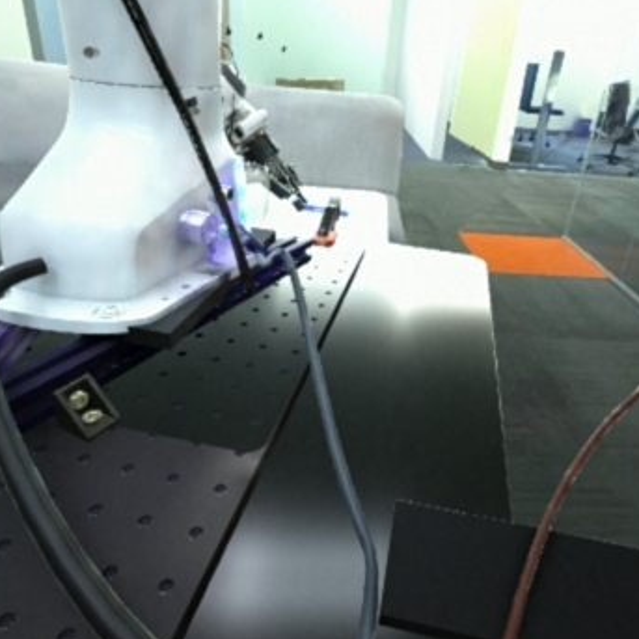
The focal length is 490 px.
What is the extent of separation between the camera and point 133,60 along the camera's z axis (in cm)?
33.1

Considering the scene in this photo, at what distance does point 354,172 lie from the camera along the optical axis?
6.465ft

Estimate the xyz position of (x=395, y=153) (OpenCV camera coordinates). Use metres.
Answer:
(0.314, -0.678, 1.903)

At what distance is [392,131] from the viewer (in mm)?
1864

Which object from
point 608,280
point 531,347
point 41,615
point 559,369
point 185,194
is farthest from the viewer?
point 608,280

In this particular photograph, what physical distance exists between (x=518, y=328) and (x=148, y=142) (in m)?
1.806

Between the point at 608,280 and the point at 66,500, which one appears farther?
the point at 608,280

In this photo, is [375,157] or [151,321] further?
[375,157]

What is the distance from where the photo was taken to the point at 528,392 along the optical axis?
1548 mm

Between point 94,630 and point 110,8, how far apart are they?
0.342m

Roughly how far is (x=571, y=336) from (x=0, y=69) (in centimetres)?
247.1

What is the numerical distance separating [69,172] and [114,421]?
0.556 feet

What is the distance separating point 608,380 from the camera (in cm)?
160.9

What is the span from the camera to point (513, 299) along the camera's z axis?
6.944ft

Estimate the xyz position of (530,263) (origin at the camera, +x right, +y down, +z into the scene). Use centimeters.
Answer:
(112.7, -30.2, 248.0)

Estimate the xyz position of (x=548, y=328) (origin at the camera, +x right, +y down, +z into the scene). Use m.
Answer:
(0.931, 0.034, 1.900)

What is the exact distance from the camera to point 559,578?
0.744 feet

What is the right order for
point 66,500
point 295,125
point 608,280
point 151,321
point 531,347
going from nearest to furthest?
1. point 66,500
2. point 151,321
3. point 531,347
4. point 295,125
5. point 608,280

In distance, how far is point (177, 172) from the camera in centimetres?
35.4

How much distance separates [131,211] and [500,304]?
6.449 ft

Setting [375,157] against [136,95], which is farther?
[375,157]

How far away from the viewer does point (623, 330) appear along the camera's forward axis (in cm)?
190.6

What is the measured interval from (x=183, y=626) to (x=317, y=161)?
1.925m
